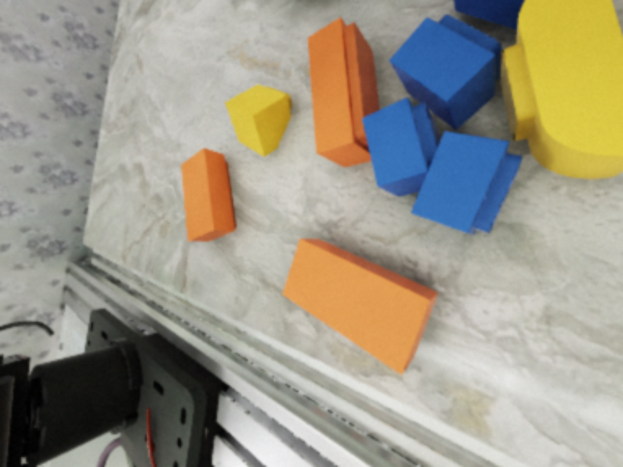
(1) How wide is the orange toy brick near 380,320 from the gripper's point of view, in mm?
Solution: 35
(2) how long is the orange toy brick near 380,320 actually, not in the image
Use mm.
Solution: 64
